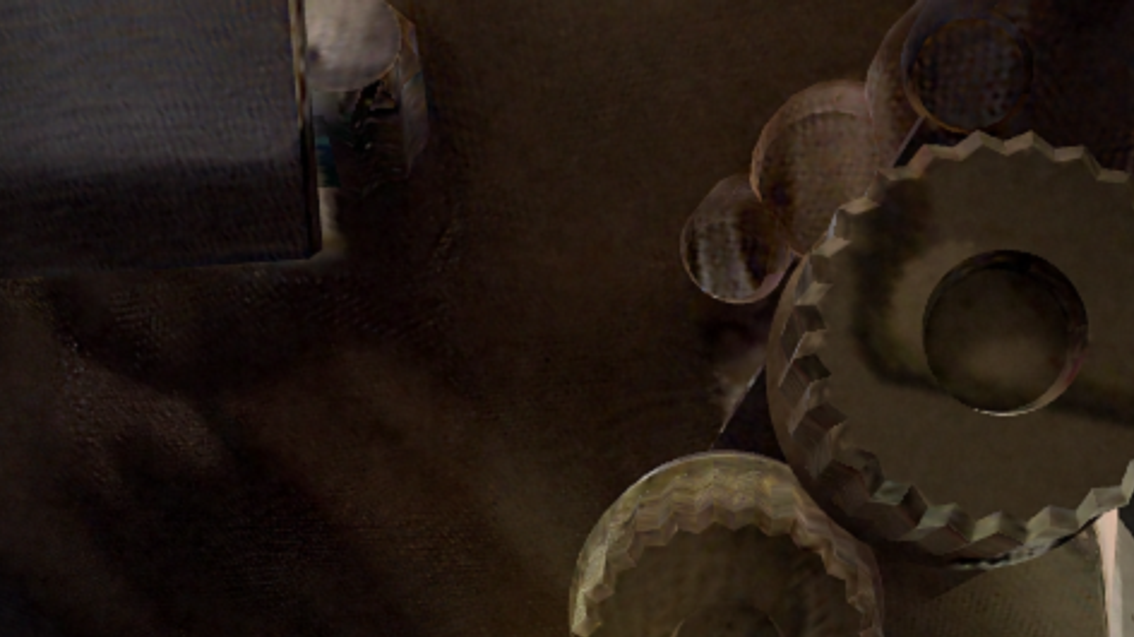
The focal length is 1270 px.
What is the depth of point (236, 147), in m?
0.122
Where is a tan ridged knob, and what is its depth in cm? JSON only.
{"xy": [743, 614], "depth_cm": 10.4}
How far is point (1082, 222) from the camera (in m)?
0.076
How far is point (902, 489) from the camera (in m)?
0.077
